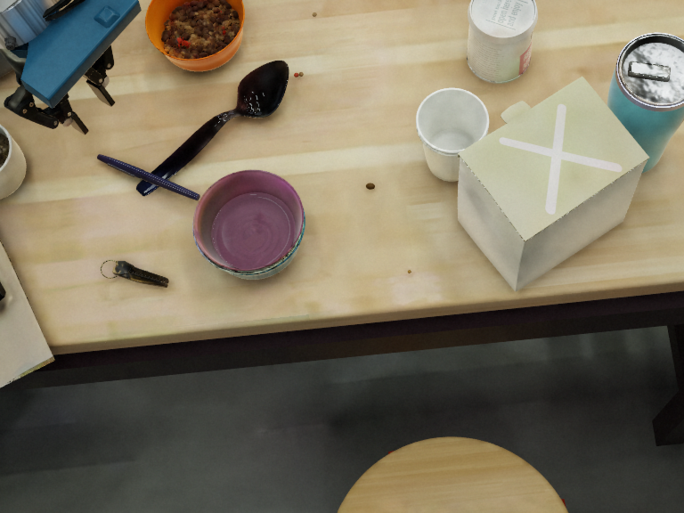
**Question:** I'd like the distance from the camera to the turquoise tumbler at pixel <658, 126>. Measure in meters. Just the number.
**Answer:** 1.09

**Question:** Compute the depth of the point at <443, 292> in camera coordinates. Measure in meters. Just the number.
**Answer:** 1.19

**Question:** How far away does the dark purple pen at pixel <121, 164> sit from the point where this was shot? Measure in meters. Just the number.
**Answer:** 1.27

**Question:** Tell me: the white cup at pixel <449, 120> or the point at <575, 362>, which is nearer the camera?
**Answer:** white cup at pixel <449, 120>

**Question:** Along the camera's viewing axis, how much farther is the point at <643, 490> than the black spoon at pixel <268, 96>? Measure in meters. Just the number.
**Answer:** 0.74

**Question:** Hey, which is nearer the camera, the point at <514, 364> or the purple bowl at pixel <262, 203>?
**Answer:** purple bowl at pixel <262, 203>

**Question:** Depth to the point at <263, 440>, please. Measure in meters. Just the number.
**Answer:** 2.14

